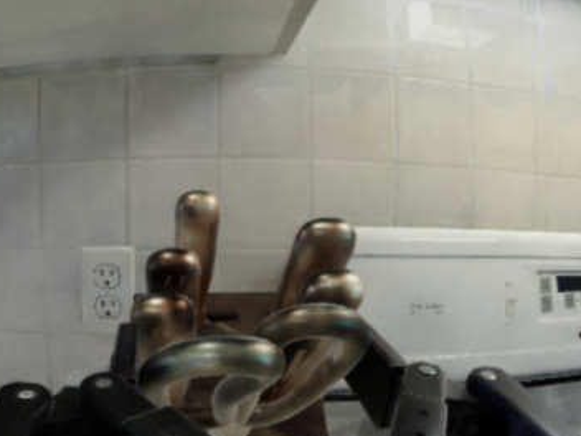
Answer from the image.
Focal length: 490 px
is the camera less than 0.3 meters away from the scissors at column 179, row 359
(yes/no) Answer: yes
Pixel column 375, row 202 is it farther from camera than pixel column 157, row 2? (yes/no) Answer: yes
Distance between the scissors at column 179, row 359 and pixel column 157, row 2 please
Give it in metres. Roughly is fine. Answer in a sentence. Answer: The 3D distance between the scissors at column 179, row 359 and pixel column 157, row 2 comes to 0.35 meters.
